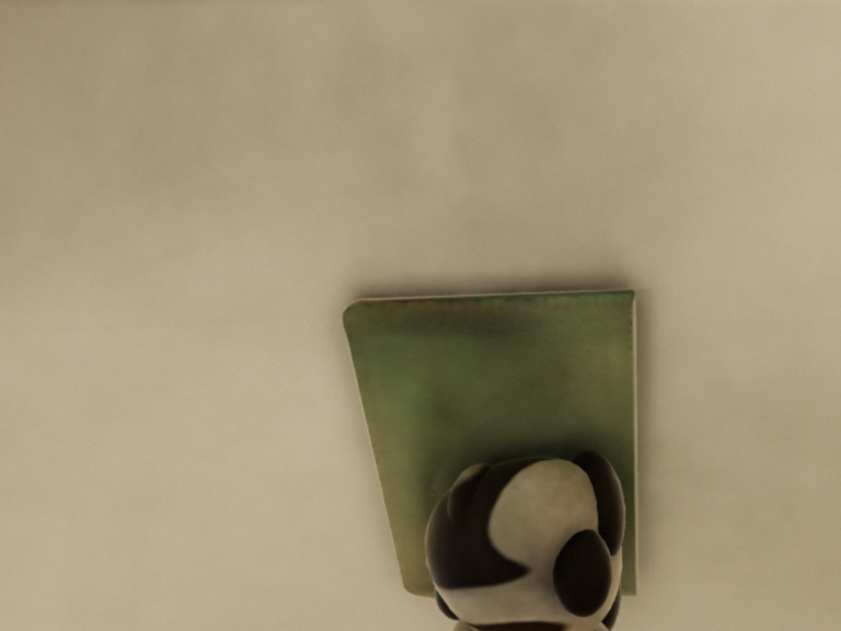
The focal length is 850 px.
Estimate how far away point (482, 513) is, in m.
0.125
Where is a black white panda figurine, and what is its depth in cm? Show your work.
Position in the image: (549, 518)
Endpoints: (424, 540), (621, 540)
Apparent size = 621 - 424 = 197 px
Actual size ≈ 3.1 cm
Distance from the camera = focal length * actual size / apparent size = 850 * 3.1 / 197 = 13.4 cm
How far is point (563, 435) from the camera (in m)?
0.141
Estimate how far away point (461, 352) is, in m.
0.132
